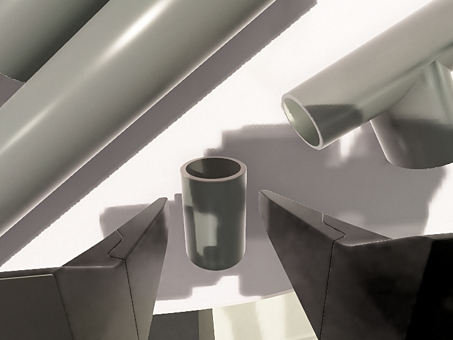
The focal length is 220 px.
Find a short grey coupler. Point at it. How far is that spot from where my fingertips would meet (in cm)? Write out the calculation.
Where the fingertips would meet: at (214, 204), depth ≈ 10.9 cm
Short grey coupler: at (213, 206), depth ≈ 9.0 cm
Ahead = object depth − fingertip depth = 9.0 − 10.9 = -1.9 cm
Right of the fingertips ≈ -0.1 cm
Down from the fingertips ≈ -0.4 cm
Distance = √(ahead² + right² + down²) = √((-1.9)² + (-0.1)² + (-0.4)²) = 1.9 cm
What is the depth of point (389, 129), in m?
0.10
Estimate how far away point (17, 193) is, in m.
0.08
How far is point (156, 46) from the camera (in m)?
0.07
